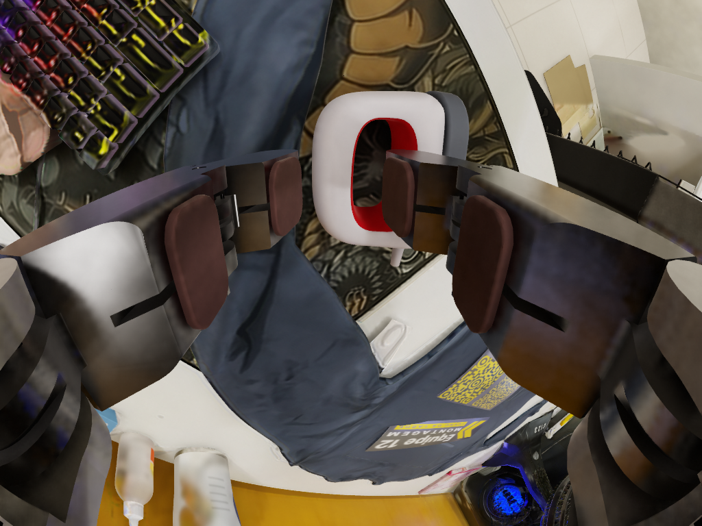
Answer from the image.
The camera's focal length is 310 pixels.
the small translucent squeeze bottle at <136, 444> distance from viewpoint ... 26.6 centimeters
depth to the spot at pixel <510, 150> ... 24.4 centimeters
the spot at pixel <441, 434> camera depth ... 50.2 centimeters
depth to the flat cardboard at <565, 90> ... 113.6 centimeters
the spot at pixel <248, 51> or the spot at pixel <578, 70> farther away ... the spot at pixel <578, 70>
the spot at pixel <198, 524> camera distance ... 22.9 centimeters
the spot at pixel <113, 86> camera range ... 10.7 centimeters
